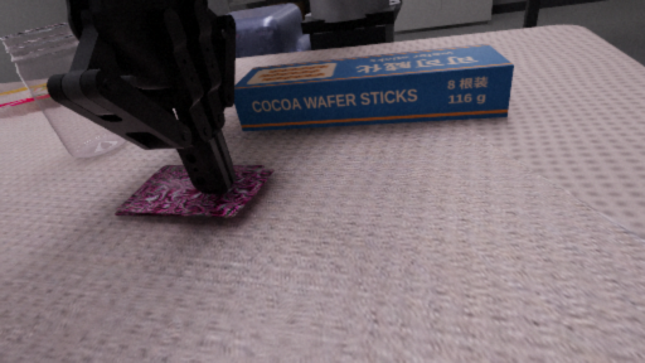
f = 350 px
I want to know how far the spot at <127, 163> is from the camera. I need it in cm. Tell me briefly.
Looks like 30.6 centimetres.

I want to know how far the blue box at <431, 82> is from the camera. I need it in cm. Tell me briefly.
Looks like 25.7 centimetres.

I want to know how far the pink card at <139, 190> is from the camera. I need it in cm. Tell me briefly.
Looks like 25.0 centimetres.

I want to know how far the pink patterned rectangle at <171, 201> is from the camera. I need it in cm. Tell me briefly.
Looks like 22.7 centimetres.

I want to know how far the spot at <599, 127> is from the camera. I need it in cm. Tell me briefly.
Looks like 23.1 centimetres.

